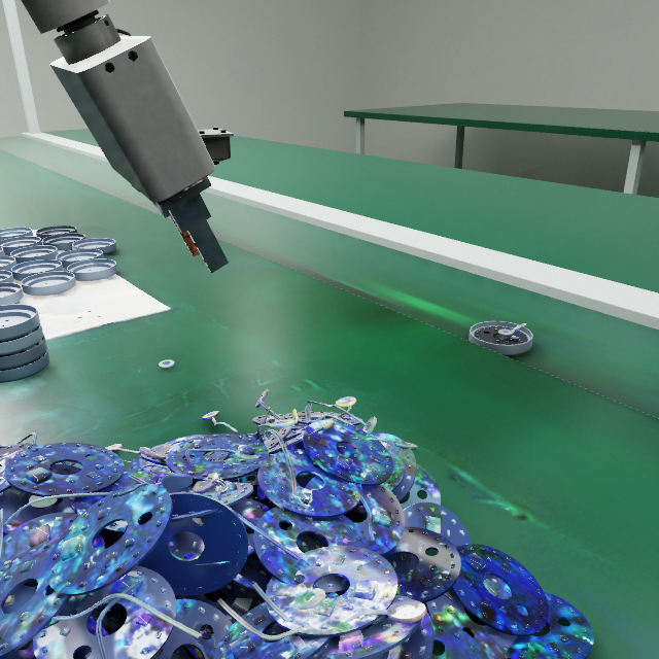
Of the pair the blue-grey round casing at x=51, y=284 and point x=274, y=231, the one farther out is point x=274, y=231.
The depth of the blue board at x=76, y=558 is 24 centimeters.
Measured from the camera, the white rectangular sheet at x=64, y=320 is 69 centimeters away.
Point x=625, y=465 has a depth from the camera of 43 centimeters.
From the viewpoint of this photo, point x=316, y=561 is 27 centimeters away.
